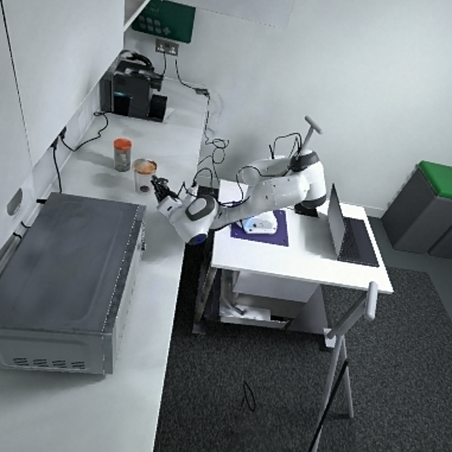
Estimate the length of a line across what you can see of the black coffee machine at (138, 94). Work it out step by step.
True span ≈ 28.2 cm
Edges: (134, 117), (144, 65)
Span in pixels = sqrt((144 - 134)^2 + (117 - 65)^2) = 53 px
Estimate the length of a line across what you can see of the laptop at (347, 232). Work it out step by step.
True span ≈ 43.2 cm
Edges: (332, 184), (358, 264)
Span in pixels = sqrt((358 - 332)^2 + (264 - 184)^2) = 84 px
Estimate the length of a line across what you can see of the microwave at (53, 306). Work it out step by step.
True span ≈ 47.7 cm
Edges: (44, 369), (70, 194)
Span in pixels = sqrt((70 - 44)^2 + (369 - 194)^2) = 177 px
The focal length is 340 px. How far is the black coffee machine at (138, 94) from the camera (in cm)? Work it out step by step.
Distance = focal length * true span / span in pixels = 340 * 28.2 / 53 = 180.9 cm
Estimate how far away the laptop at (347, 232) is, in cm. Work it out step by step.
Distance = focal length * true span / span in pixels = 340 * 43.2 / 84 = 174.9 cm
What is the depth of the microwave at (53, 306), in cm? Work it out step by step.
Distance = focal length * true span / span in pixels = 340 * 47.7 / 177 = 91.6 cm
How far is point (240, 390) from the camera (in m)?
1.84
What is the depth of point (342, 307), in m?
2.41
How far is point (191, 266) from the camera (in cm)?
235.2
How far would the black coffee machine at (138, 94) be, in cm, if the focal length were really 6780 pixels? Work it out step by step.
Distance = focal length * true span / span in pixels = 6780 * 28.2 / 53 = 3607.5 cm
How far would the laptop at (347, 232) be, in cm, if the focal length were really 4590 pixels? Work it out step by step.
Distance = focal length * true span / span in pixels = 4590 * 43.2 / 84 = 2360.6 cm
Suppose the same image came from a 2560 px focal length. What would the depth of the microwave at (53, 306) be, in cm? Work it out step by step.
Distance = focal length * true span / span in pixels = 2560 * 47.7 / 177 = 689.9 cm
